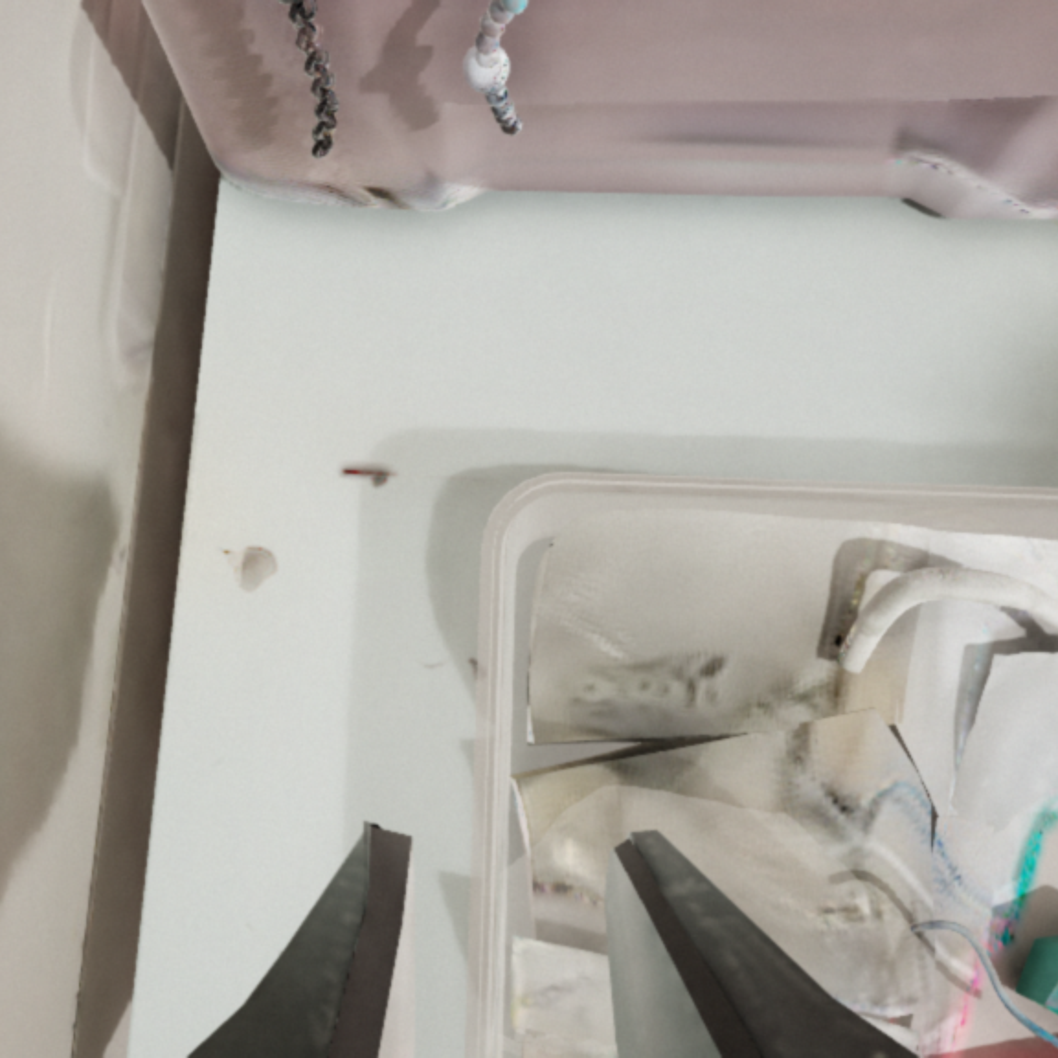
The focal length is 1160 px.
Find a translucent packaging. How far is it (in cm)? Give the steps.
Position in the image: (998, 693)
Edge pixels: (990, 534), (990, 826)
Size in the image = 826 - 534 = 292 px
True size ~ 5.0 cm
Depth = focal length * true size / size in the image = 1160 * 5.0 / 292 = 19.9 cm
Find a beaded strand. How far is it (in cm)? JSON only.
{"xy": [491, 67], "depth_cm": 16.1}
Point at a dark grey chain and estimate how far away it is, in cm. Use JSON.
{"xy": [327, 125], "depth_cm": 18.4}
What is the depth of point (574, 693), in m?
0.201
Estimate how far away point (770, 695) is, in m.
0.198
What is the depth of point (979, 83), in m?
0.184
